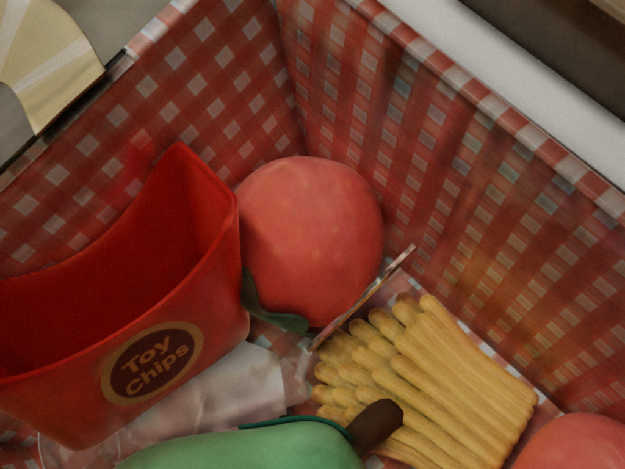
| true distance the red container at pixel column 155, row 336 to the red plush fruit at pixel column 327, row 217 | 0.057 metres |
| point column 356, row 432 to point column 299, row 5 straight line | 0.119 metres |
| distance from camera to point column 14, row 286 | 0.183 metres |
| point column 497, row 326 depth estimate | 0.214 metres |
